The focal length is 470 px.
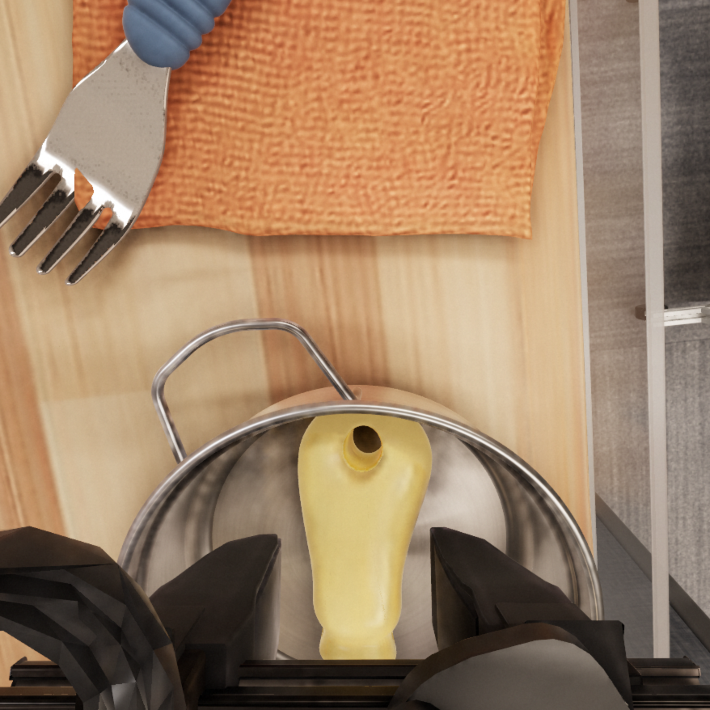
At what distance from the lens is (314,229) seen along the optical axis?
0.338 ft

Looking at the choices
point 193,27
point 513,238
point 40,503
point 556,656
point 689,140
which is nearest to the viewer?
point 556,656

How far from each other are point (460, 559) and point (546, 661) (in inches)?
1.59

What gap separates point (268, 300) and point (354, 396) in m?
0.037

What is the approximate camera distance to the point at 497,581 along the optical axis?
8.7 cm

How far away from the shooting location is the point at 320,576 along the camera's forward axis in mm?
105

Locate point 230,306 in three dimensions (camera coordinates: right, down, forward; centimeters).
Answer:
(-3.0, -1.2, 11.5)

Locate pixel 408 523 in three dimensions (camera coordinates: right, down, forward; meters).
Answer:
(0.011, 0.035, 0.103)

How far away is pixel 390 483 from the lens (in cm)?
10.0

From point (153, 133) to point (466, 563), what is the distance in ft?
0.356

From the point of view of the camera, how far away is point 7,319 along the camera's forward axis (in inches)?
4.60

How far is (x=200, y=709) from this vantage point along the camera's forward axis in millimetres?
66

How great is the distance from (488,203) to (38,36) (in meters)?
0.108

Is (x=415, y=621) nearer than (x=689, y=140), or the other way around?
(x=415, y=621)

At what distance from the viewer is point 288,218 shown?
0.102 meters

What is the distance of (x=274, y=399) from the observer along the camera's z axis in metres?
0.120
